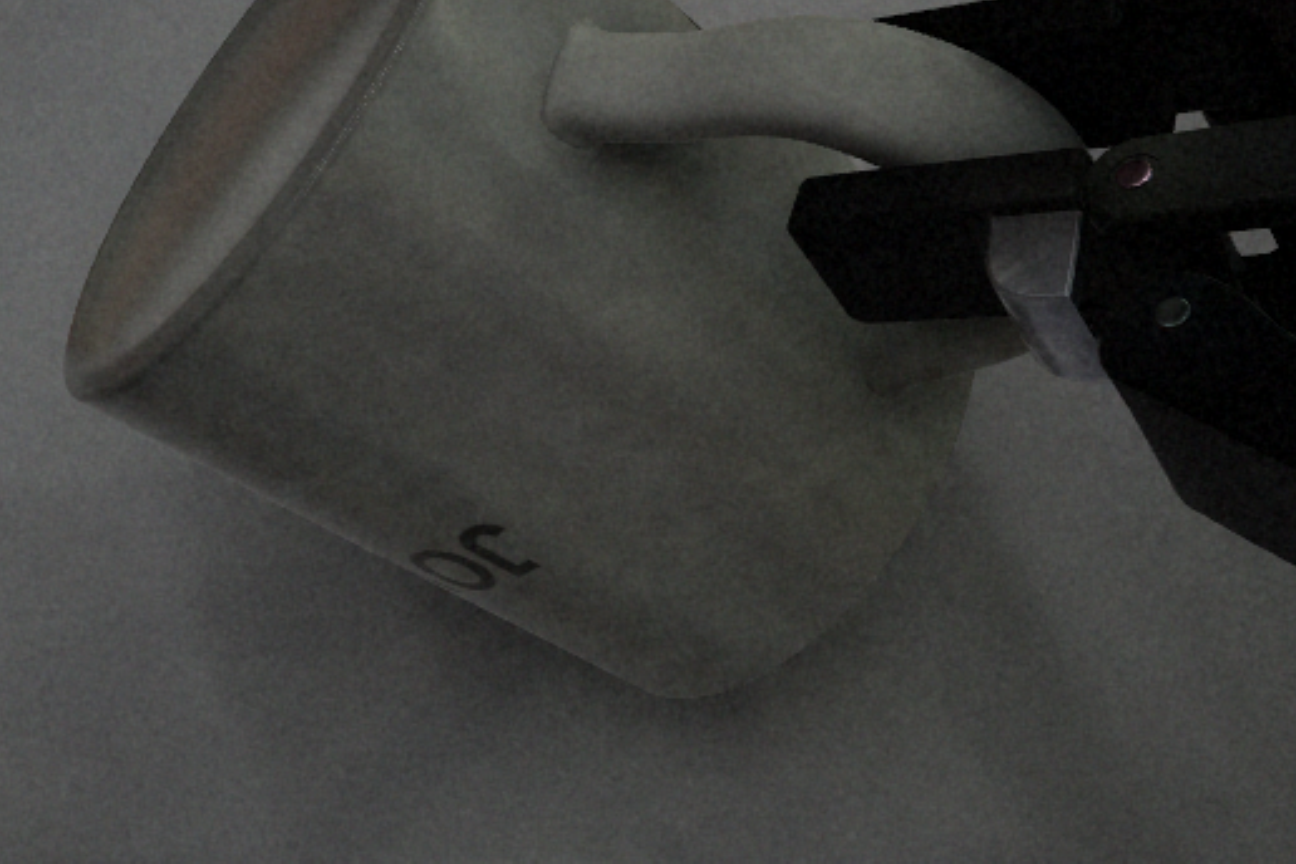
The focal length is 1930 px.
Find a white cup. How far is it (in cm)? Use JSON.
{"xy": [465, 297], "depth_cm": 24.3}
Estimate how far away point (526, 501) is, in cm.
26.0
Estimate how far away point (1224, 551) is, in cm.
32.7
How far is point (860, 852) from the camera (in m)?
0.308
